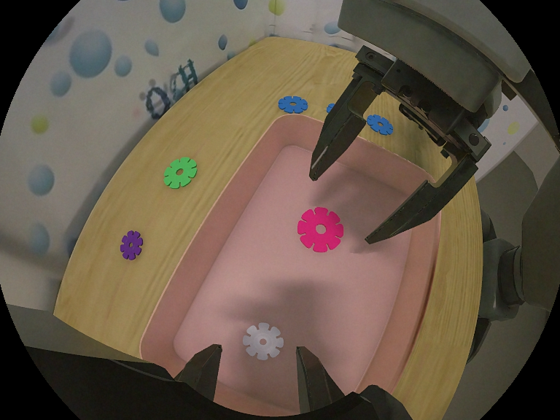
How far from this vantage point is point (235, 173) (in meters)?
0.15

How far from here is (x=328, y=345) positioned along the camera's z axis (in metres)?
0.13

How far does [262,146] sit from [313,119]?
0.06 meters

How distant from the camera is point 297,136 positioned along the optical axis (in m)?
0.20

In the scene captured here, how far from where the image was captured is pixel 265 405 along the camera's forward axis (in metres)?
0.11

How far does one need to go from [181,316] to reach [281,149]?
189 millimetres

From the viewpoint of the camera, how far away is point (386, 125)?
239mm

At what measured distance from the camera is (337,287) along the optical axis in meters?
0.15

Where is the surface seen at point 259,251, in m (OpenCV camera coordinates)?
(-0.018, 0.035, 0.166)

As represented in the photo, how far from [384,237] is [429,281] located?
7.4 cm

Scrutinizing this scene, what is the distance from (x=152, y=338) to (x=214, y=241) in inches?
3.73

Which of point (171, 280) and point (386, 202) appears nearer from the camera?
point (171, 280)

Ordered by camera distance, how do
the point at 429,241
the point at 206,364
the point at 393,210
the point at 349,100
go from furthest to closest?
the point at 393,210, the point at 429,241, the point at 349,100, the point at 206,364

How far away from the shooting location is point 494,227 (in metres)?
0.96

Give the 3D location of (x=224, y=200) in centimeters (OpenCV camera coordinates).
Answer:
(-4.2, -0.7, 14.8)

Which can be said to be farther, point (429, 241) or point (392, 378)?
point (429, 241)

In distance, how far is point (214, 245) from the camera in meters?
0.15

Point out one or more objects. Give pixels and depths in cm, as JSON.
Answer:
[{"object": "pink snowflake block", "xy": [327, 220], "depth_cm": 17.6}, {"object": "purple snowflake block", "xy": [138, 242], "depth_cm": 16.4}, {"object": "white snowflake block", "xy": [253, 348], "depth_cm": 12.9}, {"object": "green snowflake block", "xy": [189, 164], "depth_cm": 20.3}, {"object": "blue snowflake block", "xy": [386, 125], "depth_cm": 23.9}]
